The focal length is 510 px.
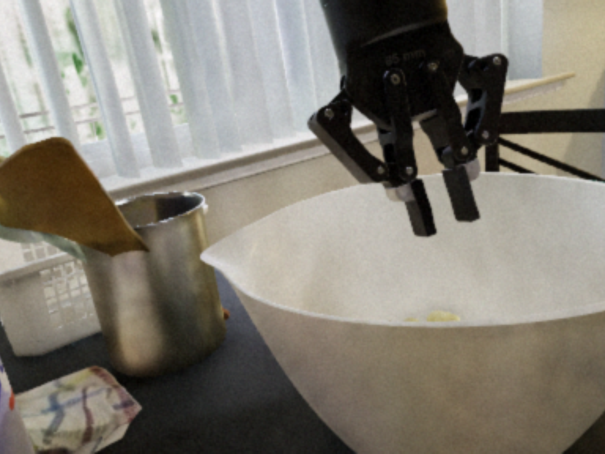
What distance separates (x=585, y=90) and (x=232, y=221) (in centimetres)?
137.0

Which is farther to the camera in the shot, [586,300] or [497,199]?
[497,199]

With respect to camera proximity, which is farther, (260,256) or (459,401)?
(260,256)

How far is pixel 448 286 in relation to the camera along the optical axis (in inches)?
18.61

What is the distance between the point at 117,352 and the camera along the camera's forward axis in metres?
0.51

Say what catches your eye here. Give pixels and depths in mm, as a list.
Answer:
- silver metal utensil holder [164,290]: 483 mm
- wooden utensil [46,194]: 393 mm

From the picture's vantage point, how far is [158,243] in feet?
1.54

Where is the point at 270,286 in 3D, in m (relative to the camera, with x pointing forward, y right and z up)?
(0.406, -0.026, -0.047)

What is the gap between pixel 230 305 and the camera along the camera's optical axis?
64.7 centimetres

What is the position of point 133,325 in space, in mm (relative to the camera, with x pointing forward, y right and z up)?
(489, -164, -96)

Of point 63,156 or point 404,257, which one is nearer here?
point 63,156

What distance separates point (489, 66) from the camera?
0.33 m

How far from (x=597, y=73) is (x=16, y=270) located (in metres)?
1.87

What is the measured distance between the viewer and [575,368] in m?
0.24

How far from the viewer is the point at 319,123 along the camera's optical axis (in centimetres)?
30.9

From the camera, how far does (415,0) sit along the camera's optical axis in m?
0.29

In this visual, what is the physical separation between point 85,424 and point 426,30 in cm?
40.9

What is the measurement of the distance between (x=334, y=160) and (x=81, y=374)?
760 mm
